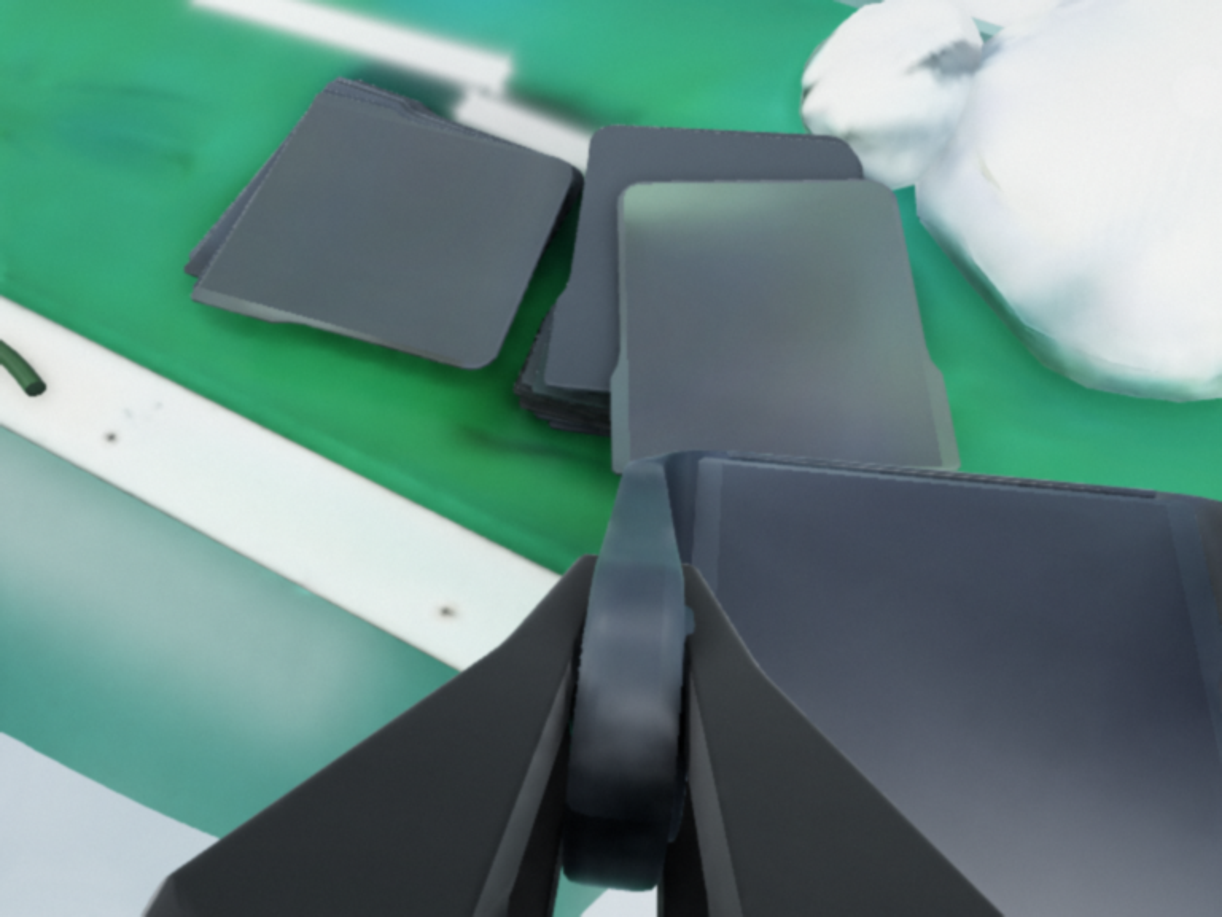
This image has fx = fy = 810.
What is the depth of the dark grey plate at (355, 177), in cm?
40.5
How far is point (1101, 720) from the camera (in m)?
0.196
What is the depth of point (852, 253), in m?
0.354
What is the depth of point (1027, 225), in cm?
38.4
